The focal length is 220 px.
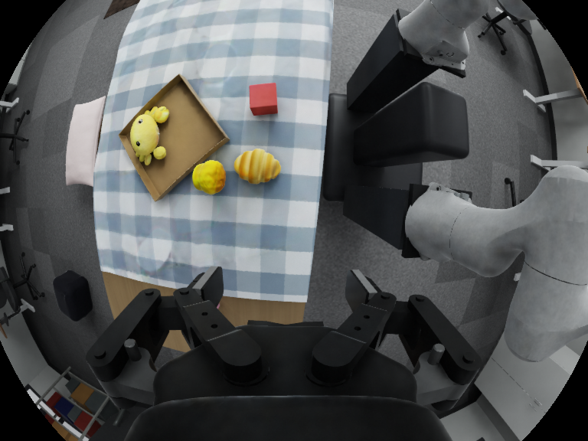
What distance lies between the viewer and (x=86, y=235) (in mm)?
1157

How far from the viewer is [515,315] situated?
0.15 meters

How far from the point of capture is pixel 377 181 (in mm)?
977

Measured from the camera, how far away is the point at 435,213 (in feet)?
1.19

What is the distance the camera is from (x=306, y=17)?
36.2 centimetres

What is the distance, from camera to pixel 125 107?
1.256 ft

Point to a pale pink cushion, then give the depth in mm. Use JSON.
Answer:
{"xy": [81, 158], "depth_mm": 812}

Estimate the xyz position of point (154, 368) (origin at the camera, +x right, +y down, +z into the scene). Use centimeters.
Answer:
(-5.2, 5.6, 5.7)

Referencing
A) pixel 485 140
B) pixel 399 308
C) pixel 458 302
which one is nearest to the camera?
pixel 399 308

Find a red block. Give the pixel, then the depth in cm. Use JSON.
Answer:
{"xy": [261, 101], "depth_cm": 35.6}

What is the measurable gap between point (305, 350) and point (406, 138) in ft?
1.85

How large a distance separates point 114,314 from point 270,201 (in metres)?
0.62

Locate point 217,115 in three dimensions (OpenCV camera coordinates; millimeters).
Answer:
(-161, -219, 403)

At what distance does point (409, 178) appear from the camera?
97.7 cm

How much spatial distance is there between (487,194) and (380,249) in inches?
40.37

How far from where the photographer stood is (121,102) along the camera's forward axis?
379mm

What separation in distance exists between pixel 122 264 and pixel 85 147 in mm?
994

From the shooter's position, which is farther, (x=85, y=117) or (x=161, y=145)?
(x=85, y=117)

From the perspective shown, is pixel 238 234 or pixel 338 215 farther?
pixel 338 215

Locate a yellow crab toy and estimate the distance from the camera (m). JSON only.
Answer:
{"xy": [146, 138], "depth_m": 0.354}
